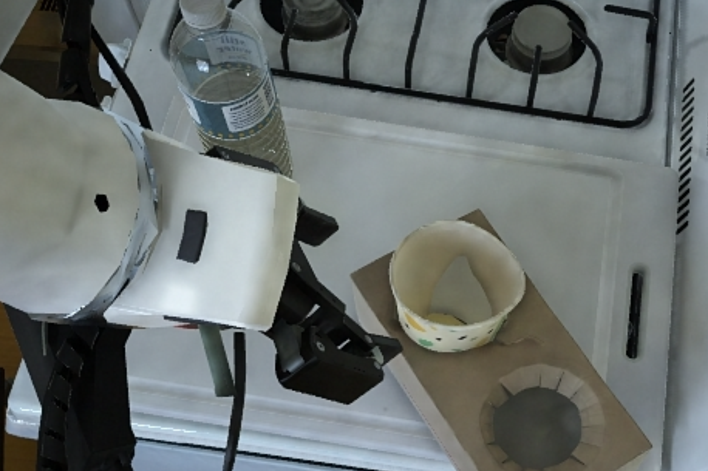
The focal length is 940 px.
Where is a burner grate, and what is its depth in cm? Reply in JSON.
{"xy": [648, 105], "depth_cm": 88.7}
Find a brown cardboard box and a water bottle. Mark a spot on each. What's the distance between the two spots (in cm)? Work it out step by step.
Brown cardboard box: pixel (555, 405), depth ≈ 71.3 cm
Water bottle: pixel (231, 47), depth ≈ 61.7 cm
Difference across the image ≈ 32.8 cm
Depth difference = 71.3 - 61.7 = 9.6 cm
Straight-line distance = √(difference across the image² + depth difference²) = √(32.8² + 9.6²) = 34.2 cm
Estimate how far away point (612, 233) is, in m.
0.783
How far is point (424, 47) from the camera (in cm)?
93.2
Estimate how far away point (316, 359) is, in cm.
45.7
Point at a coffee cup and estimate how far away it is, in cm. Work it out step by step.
Location: (507, 281)
Edges: (413, 339), (487, 231)
Size in the image = √((487 - 413)² + (339 - 231)²) = 131 px
Real size ≈ 9.0 cm
Distance from the camera = focal length × real size / size in the image = 940 × 9.0 / 131 = 64.6 cm
